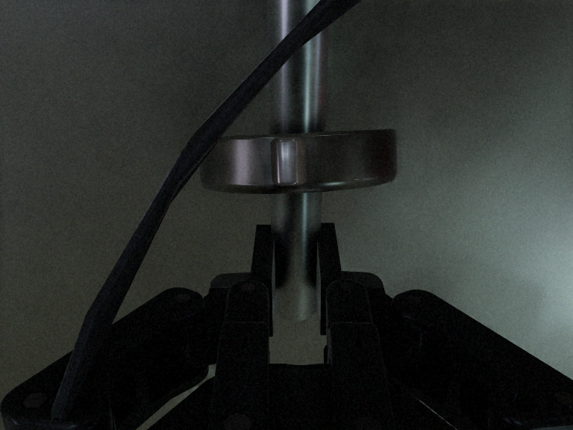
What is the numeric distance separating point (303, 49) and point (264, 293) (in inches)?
2.68

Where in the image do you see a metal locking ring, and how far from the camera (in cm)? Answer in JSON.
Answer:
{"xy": [243, 173], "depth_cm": 17.1}

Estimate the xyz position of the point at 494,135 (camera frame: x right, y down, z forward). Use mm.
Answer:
(103, -39, 289)

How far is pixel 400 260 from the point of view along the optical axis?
323mm

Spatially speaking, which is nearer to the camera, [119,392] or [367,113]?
[119,392]

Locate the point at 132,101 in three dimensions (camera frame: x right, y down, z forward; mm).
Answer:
(-74, -55, 281)

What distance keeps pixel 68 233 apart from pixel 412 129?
18.8cm

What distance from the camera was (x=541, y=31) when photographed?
26.6cm

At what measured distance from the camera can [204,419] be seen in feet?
0.41

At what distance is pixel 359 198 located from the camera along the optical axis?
12.02 inches

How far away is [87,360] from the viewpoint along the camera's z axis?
0.407 ft

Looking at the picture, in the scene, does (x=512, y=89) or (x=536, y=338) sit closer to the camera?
(x=512, y=89)

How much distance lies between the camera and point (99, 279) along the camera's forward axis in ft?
1.08

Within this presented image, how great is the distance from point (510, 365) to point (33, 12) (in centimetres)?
24.2

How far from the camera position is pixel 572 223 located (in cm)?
31.3

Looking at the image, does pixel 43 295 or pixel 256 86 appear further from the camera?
pixel 43 295

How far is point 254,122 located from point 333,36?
5.5 cm

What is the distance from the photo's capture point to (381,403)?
0.400 ft
